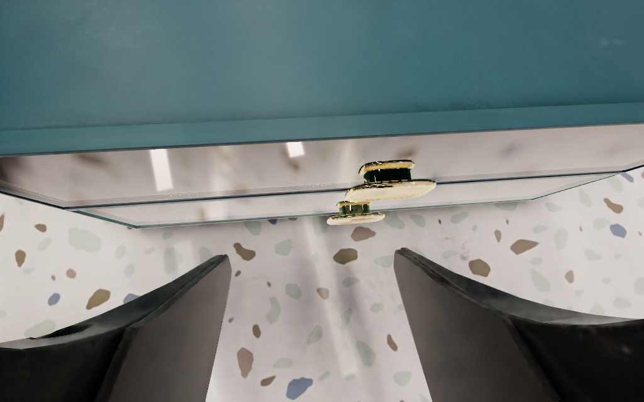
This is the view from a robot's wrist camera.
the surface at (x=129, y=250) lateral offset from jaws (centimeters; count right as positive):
-14.2
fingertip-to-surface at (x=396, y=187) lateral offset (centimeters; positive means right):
+3.5
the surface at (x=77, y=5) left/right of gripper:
left
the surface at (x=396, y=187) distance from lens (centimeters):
13.2
